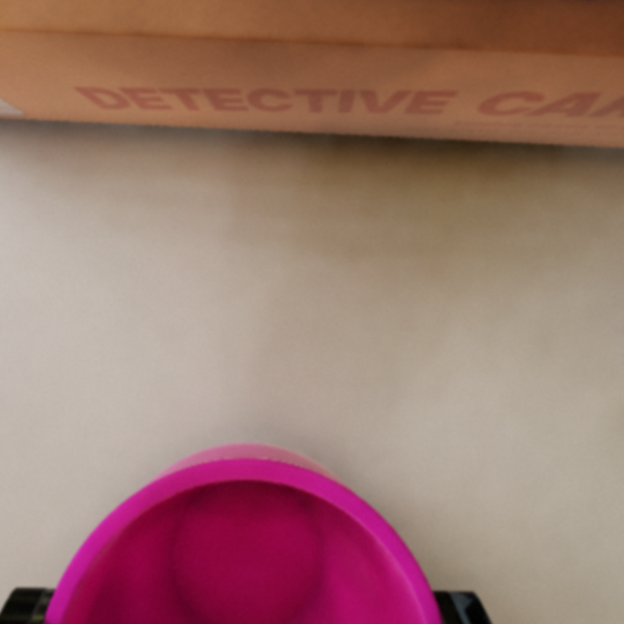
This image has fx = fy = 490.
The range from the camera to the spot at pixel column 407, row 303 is 12.6cm.
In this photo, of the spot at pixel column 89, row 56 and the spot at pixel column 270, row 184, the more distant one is the spot at pixel column 270, row 184.
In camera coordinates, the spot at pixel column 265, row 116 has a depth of 10.3cm.
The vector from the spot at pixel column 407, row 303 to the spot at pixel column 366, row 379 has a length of 2.1cm.
